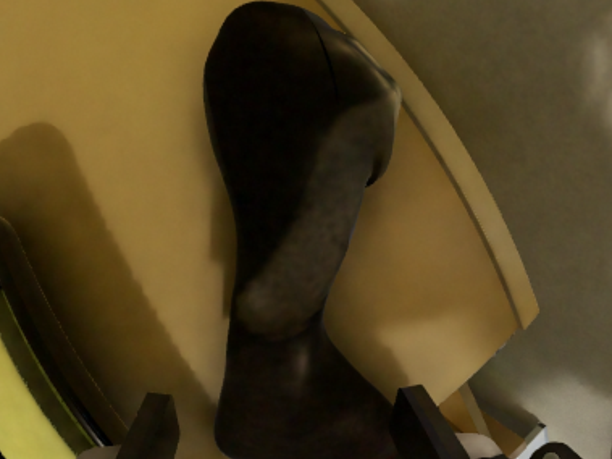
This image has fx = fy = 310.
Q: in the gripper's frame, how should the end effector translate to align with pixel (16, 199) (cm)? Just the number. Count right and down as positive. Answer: [-14.4, -6.6]
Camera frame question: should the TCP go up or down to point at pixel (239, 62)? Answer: up
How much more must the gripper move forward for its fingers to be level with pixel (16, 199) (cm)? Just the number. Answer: 4.8
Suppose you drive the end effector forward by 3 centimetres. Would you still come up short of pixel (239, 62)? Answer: no
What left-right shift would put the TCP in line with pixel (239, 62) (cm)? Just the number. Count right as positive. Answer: -1.6
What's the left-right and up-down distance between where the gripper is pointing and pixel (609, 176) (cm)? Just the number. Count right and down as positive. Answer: [21.7, -8.0]
